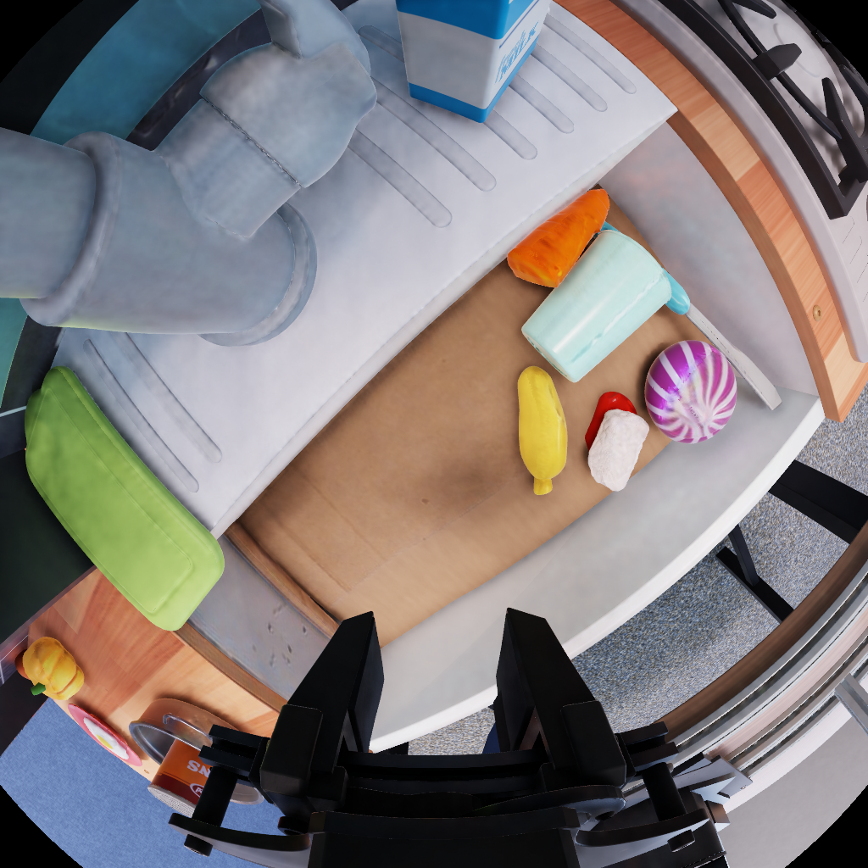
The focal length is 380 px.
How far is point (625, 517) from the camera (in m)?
0.192
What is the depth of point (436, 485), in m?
0.224
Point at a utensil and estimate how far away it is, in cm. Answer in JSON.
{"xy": [728, 351], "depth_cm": 15.3}
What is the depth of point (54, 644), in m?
0.156
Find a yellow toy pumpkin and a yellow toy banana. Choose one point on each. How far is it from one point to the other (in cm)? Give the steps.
Yellow toy pumpkin: pixel (63, 659), depth ≈ 15.5 cm
Yellow toy banana: pixel (537, 422), depth ≈ 18.3 cm
Offset across the image ≈ 37.3 cm
Depth offset = 18.3 - 15.5 = 2.8 cm
Straight-line distance = √(offset across the image² + depth offset²) = √(37.3² + 2.8²) = 37.4 cm
